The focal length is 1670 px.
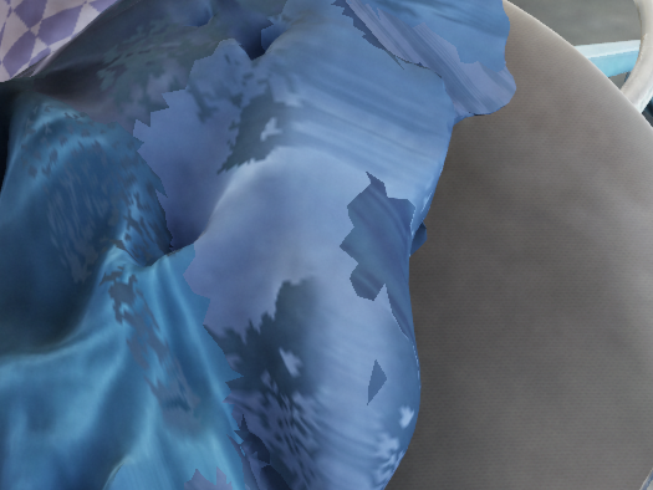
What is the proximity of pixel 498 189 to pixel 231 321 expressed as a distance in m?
0.183

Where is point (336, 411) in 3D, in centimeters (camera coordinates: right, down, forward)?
(0.3, 4.1, 41.6)

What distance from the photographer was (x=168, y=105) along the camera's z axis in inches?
18.62

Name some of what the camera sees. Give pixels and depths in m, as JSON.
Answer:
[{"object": "blue cloth", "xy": [207, 285], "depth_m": 0.438}]

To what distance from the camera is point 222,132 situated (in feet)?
1.535

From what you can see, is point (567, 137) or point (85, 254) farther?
point (567, 137)

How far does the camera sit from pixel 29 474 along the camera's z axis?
0.413m

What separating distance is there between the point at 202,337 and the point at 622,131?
0.806 feet

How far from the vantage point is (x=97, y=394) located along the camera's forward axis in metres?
0.423

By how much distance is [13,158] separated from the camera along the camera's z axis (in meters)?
0.459

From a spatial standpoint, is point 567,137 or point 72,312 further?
point 567,137

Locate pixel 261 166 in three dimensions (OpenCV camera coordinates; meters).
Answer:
(-0.017, -0.021, 0.449)

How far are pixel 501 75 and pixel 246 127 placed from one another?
0.317 feet

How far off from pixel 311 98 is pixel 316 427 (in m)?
0.098

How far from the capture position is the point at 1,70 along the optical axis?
23.42 inches

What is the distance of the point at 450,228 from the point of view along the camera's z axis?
22.71 inches

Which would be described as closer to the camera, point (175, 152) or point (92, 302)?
point (92, 302)

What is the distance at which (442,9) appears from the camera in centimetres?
52.0
